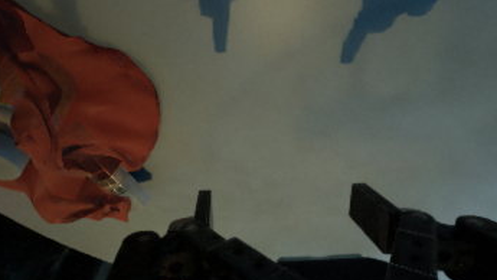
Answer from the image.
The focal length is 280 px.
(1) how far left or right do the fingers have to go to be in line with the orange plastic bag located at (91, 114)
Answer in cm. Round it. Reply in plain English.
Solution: The left-right offset of the orange plastic bag located at (91, 114) with respect to the end effector is 14 centimeters left.
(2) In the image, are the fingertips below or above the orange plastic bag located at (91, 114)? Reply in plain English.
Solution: In the image, the fingertips are below the orange plastic bag located at (91, 114).
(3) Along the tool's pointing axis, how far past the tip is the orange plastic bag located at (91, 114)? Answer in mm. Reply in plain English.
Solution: Ignoring sideways offset, the orange plastic bag located at (91, 114) is ahead of the fingertips along the gripper's axis by 73 millimeters.
